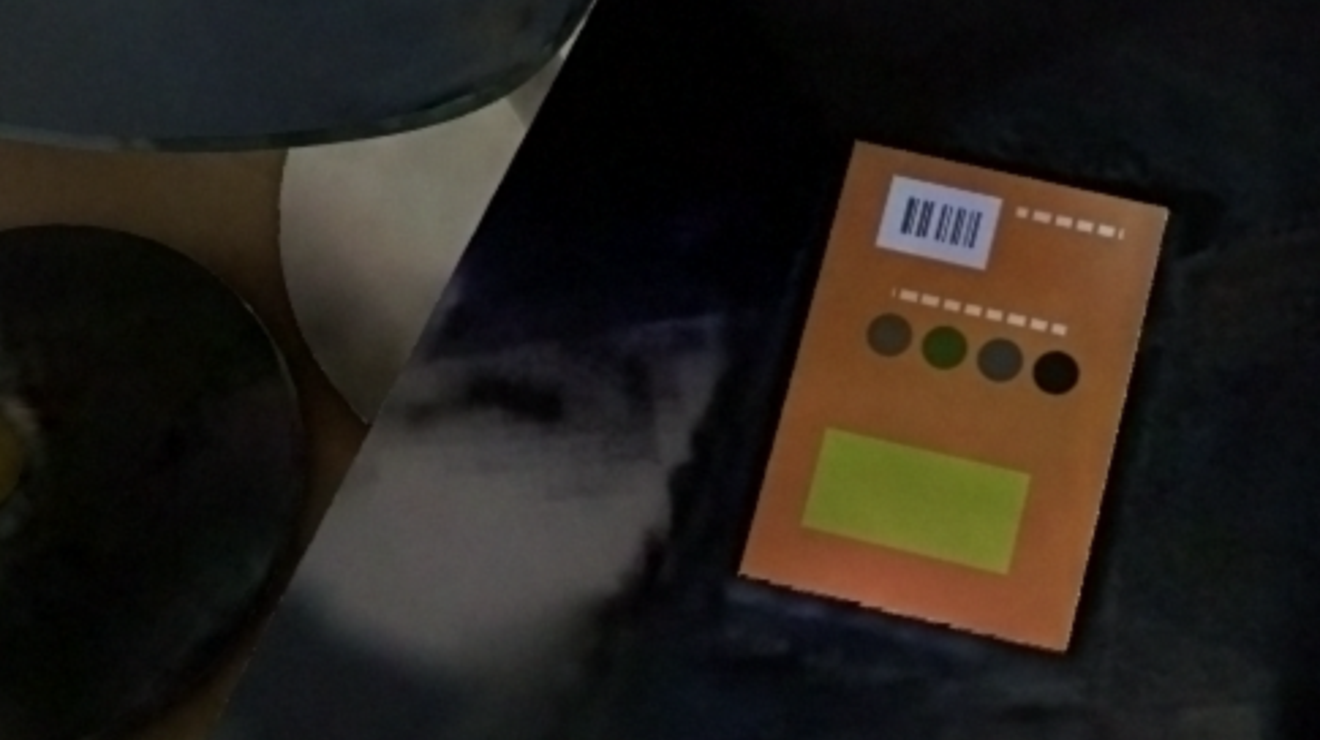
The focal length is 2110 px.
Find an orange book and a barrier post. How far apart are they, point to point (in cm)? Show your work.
Orange book: pixel (1000, 341), depth ≈ 85.0 cm
Barrier post: pixel (161, 480), depth ≈ 124.1 cm
Offset across the image ≈ 47.2 cm
Depth offset = 124.1 − 85.0 = 39.1 cm
Distance = √(offset across the image² + depth offset²) = √(47.2² + 39.1²) = 61.3 cm
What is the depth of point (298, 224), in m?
1.30
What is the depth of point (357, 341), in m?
1.27
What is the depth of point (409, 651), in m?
0.84
